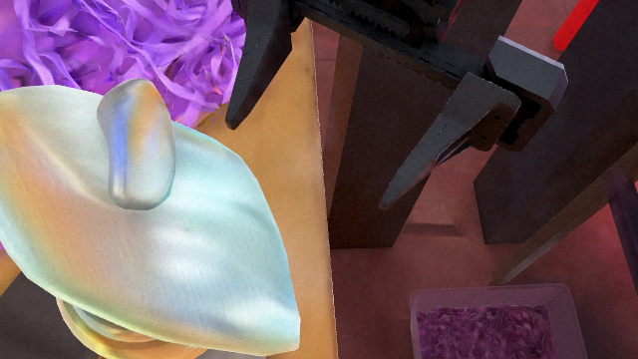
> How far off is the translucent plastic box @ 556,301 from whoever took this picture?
103.8 cm
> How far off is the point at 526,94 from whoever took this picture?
27.0 cm
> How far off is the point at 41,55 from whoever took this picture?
38.2 cm
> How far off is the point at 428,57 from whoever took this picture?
30.3 cm
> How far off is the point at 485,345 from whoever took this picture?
101.0 cm
